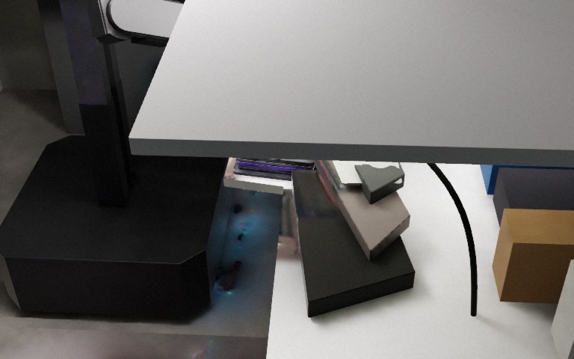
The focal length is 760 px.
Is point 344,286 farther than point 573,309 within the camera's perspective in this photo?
Yes

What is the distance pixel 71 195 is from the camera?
2280 mm

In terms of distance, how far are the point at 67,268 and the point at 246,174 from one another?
2.707ft

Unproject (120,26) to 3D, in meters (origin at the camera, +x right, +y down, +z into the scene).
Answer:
(-0.329, -0.303, 1.499)

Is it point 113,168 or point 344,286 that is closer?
point 344,286

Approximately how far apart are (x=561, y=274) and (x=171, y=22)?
0.91 metres

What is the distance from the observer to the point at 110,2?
4.878 feet

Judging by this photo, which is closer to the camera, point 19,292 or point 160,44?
point 160,44

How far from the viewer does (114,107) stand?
2083mm

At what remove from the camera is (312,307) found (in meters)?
1.18

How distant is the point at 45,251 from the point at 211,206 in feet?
1.58

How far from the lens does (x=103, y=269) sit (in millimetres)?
2066

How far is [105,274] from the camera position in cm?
207.8

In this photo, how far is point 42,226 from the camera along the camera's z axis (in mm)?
2164

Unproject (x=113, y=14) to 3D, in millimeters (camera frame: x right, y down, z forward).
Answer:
(-341, -324, 1490)

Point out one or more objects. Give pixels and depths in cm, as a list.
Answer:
- dark grey box (370, 176): 133.3 cm
- grey-brown rectangular block (367, 218): 128.5 cm
- black case (344, 285): 119.4 cm

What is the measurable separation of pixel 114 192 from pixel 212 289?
0.40m

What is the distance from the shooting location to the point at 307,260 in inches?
48.83
